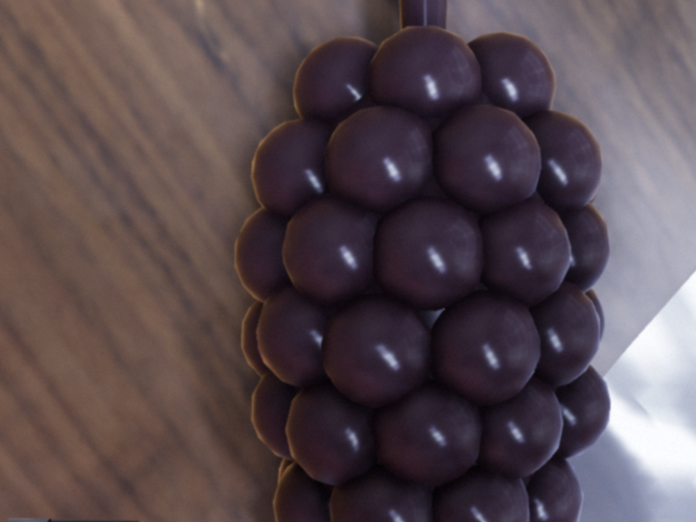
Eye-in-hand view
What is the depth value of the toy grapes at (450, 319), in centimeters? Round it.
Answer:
approximately 15 cm
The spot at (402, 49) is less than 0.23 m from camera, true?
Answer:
yep
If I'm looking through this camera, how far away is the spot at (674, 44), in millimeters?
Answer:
approximately 207 mm
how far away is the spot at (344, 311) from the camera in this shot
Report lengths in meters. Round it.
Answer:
approximately 0.15 m
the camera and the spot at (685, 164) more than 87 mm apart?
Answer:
yep
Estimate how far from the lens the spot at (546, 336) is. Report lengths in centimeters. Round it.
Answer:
approximately 16 cm
